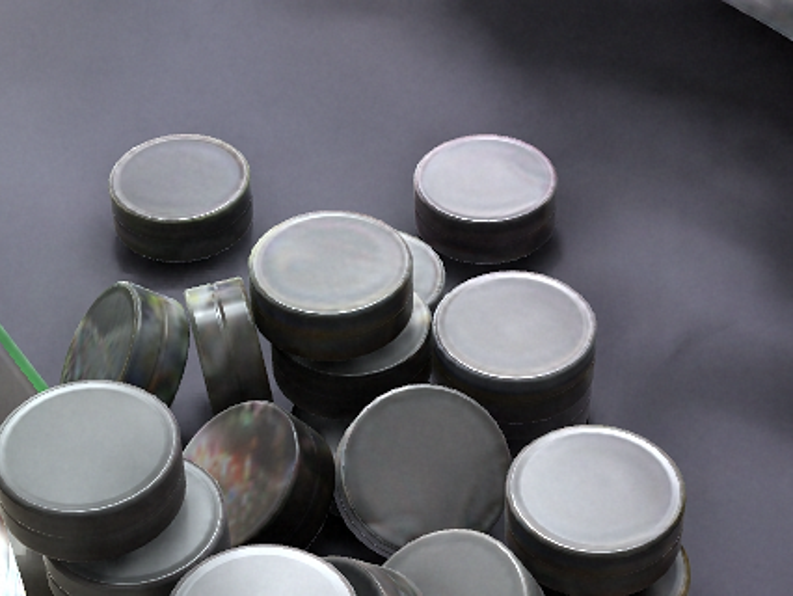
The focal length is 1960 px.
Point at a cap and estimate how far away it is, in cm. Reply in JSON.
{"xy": [605, 500], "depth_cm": 36.4}
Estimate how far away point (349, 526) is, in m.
0.382
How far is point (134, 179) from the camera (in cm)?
46.1
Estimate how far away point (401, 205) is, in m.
0.472
